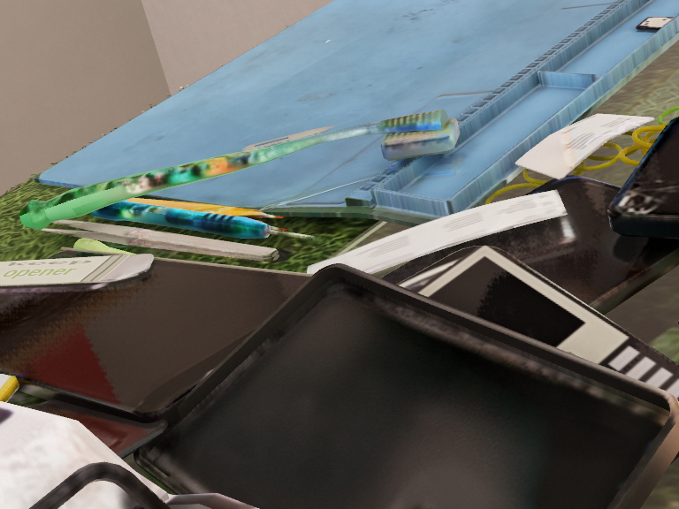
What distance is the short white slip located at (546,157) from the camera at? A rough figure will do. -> 54 centimeters.
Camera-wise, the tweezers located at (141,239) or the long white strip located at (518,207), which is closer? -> The long white strip.
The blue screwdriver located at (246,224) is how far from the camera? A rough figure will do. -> 57 centimeters.
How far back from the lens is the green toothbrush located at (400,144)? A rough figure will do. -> 56 centimeters.
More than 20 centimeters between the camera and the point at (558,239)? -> Yes.
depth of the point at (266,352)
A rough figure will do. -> 44 centimeters.
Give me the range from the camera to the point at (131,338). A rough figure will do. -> 48 centimeters.
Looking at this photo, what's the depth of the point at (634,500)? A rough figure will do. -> 33 centimeters.
